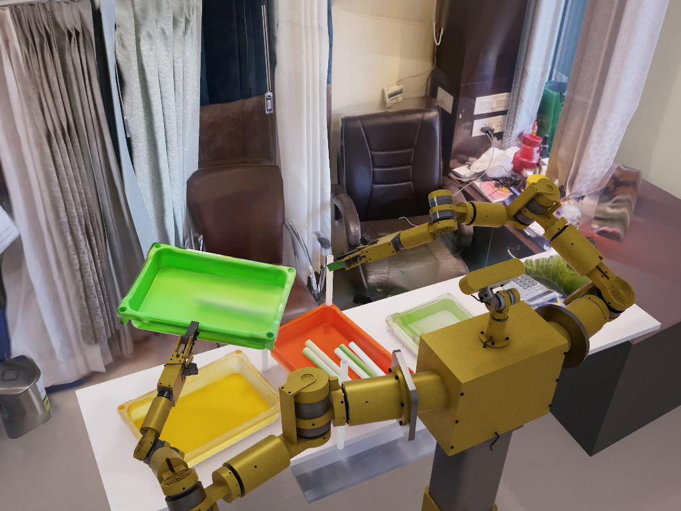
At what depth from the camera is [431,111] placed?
3454 mm

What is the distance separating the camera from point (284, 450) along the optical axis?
1559 mm

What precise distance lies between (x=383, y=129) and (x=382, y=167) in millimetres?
196

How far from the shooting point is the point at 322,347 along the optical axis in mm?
2450

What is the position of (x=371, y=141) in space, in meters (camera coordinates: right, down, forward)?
(0.147, -0.543, 3.419)

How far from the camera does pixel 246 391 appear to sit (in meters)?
2.379

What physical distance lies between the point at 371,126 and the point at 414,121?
0.218 metres

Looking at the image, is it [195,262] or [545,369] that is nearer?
[545,369]

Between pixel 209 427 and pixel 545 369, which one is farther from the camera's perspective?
pixel 209 427

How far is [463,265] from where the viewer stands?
337.6cm

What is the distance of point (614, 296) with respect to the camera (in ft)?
6.210

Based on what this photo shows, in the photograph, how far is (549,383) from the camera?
1.746 m

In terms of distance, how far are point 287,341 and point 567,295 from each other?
44.60 inches

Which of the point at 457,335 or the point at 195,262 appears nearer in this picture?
the point at 457,335

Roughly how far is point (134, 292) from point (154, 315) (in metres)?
0.119

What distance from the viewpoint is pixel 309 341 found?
7.983ft

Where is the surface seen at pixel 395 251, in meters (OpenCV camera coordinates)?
(0.150, -0.010, 1.935)
